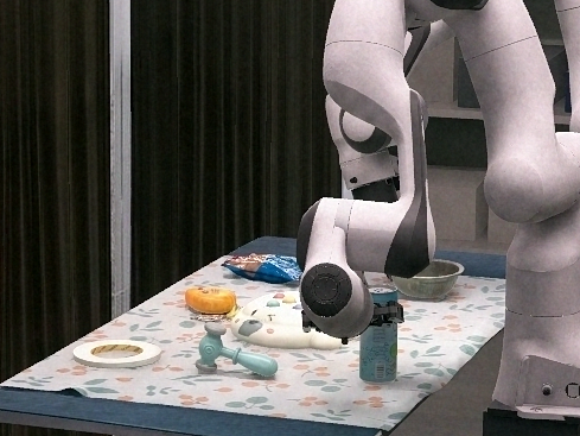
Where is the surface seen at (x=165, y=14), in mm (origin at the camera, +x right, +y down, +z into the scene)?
(-239, -389, 4450)

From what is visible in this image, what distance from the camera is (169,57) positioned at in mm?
4472

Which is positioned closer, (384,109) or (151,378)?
(384,109)

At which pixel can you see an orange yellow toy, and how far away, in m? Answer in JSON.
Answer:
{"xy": [221, 297], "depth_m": 3.875}

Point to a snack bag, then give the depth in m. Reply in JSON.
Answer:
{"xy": [272, 264], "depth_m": 4.094}

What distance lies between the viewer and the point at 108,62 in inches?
173.60

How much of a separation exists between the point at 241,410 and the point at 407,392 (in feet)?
0.851

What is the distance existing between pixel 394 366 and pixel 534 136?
0.446 m

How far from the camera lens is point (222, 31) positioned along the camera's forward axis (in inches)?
177.34

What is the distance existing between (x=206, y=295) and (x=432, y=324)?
0.380 m

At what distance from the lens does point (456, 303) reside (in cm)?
395.7

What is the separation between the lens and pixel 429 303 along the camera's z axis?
12.992 ft

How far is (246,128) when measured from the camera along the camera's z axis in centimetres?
456.7

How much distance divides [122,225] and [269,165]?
1.072 ft

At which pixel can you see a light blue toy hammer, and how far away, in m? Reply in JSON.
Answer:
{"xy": [248, 360], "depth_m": 3.518}

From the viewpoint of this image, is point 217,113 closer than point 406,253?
No

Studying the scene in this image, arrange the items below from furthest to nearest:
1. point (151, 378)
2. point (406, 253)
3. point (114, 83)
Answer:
point (114, 83)
point (151, 378)
point (406, 253)

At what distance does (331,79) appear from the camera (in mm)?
3198

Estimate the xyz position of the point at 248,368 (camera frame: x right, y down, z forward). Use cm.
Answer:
(-6.3, 22.9, 352.5)

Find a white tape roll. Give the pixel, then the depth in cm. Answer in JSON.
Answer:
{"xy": [89, 352], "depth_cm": 361.6}

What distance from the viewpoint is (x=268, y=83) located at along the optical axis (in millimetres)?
4568
